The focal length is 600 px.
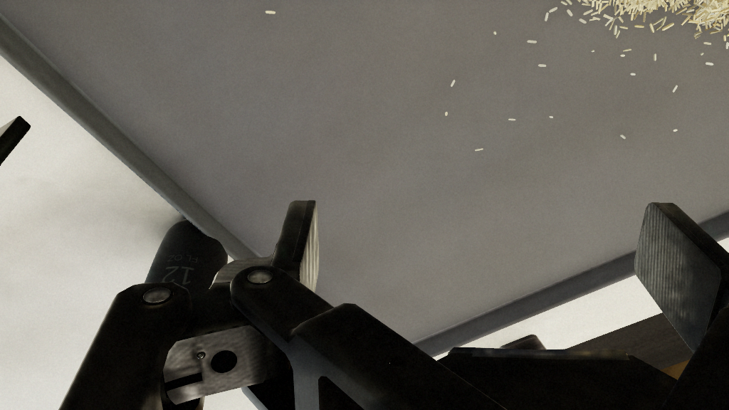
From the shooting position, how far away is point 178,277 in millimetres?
478

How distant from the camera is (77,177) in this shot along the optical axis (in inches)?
20.18

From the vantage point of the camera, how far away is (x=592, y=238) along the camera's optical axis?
576mm

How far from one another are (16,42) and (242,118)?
0.537 feet

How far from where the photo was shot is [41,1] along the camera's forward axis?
412mm

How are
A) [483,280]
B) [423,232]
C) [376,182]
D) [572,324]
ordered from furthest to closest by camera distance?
1. [572,324]
2. [483,280]
3. [423,232]
4. [376,182]

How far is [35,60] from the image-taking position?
17.00 inches

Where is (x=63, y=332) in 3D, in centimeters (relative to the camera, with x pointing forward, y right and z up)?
(64.1, -32.0, -13.5)

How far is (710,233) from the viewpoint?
0.560m

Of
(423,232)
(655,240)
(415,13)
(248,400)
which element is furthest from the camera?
(248,400)

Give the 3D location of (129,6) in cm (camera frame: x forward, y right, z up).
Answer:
(41.7, -16.2, 13.7)

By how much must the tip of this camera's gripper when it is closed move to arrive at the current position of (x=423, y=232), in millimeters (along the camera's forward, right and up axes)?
(390, 25, -24)

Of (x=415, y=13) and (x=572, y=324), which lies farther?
(x=572, y=324)

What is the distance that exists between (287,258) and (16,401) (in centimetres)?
74.8

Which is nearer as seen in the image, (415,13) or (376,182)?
(415,13)

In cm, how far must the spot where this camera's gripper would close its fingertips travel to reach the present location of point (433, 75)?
30.4

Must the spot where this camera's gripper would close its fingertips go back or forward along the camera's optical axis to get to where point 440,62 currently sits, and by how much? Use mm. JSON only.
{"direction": "forward", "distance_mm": 280}

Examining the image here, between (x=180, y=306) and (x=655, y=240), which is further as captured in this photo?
(x=655, y=240)

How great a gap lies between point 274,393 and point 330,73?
363 millimetres

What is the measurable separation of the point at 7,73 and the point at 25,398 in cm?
44.5

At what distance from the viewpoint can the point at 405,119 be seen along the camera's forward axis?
48.3 cm

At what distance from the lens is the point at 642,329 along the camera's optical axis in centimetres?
187.5

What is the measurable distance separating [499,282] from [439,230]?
0.099m

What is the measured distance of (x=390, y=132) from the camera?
19.33 inches

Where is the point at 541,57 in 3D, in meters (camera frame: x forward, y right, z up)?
(0.453, 0.133, 0.111)

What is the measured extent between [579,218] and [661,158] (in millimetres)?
87

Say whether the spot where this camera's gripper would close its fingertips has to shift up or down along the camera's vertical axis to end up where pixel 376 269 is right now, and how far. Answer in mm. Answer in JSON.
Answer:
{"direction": "down", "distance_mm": 62}
